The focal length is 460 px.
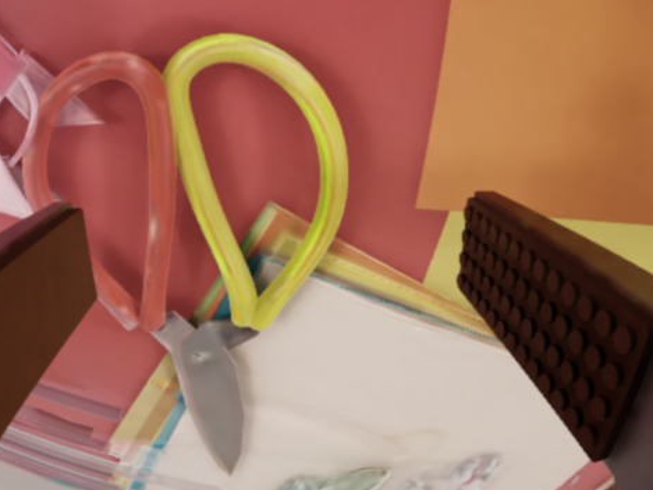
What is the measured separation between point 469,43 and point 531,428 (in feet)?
0.73

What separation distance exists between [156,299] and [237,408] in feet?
0.23

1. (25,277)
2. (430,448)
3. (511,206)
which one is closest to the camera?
(25,277)

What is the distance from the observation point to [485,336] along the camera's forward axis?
20.2 cm

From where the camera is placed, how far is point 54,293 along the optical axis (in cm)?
6.9

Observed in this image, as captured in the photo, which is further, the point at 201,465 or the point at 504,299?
the point at 201,465

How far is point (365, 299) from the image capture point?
180 mm

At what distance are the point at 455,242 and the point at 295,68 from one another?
93 mm

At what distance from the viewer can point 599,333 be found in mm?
48

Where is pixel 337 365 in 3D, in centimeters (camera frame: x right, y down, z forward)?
(0.5, 5.2, 19.6)

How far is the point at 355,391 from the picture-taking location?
20.6cm

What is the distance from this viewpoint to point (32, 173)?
5.12 inches

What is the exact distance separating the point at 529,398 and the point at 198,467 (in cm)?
18.4

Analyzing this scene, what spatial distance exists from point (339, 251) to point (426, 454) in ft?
0.49

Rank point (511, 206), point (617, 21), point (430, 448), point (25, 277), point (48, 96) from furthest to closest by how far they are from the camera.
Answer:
point (430, 448) → point (617, 21) → point (48, 96) → point (511, 206) → point (25, 277)

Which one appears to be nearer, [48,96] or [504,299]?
[504,299]

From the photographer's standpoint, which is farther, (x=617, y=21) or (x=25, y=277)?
(x=617, y=21)

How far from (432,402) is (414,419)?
0.01m

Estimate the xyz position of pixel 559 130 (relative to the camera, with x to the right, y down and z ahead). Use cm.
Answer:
(8.9, -4.2, 15.8)

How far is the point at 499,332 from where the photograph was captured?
2.94 inches

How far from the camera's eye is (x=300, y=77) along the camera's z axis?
0.12 meters

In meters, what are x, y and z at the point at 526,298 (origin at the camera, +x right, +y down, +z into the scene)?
(0.031, 0.009, 0.067)

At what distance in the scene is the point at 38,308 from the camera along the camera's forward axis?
6.2 centimetres
